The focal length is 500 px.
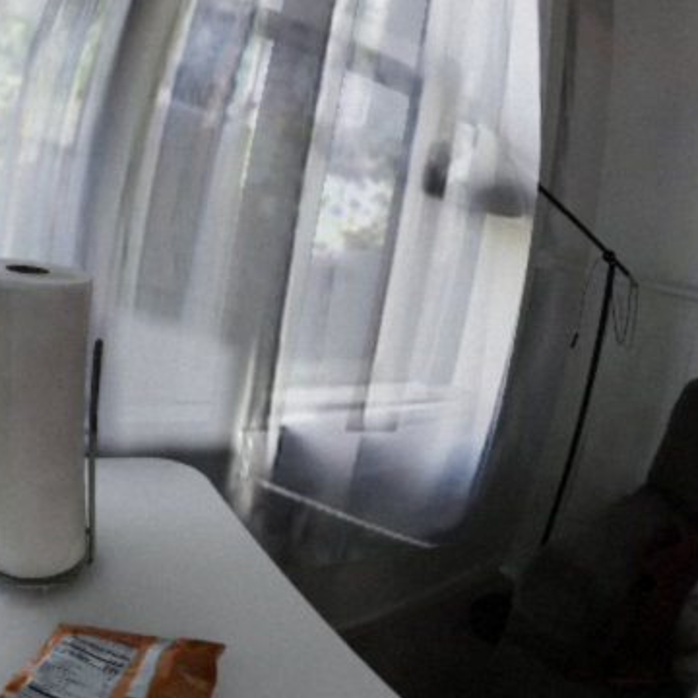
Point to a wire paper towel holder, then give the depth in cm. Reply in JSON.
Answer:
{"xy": [94, 443], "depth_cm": 40.7}

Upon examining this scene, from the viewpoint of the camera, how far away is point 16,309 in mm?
311

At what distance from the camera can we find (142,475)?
633 mm

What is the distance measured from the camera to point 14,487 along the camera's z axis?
0.340 meters

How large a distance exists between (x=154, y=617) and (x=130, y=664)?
12.4cm

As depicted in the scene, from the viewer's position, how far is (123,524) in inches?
20.28

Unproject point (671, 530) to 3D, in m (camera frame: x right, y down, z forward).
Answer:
(0.726, 0.432, 0.917)

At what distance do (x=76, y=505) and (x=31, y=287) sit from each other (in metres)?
0.209

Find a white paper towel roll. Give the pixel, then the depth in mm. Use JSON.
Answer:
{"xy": [0, 444], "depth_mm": 329}

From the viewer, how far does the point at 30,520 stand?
0.353 m

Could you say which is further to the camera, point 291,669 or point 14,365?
point 291,669

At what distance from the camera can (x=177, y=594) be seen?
0.431 meters

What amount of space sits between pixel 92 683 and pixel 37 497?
0.178 m

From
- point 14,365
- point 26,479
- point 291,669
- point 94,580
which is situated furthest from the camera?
point 94,580

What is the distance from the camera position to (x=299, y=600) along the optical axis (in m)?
0.466

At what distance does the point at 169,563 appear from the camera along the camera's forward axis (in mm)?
474

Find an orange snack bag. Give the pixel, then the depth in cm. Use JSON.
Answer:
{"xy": [140, 689], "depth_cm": 24.3}

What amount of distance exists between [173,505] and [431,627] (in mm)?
1175

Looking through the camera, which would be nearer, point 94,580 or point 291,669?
point 291,669

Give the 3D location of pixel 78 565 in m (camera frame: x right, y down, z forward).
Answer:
(-0.271, 0.227, 0.423)
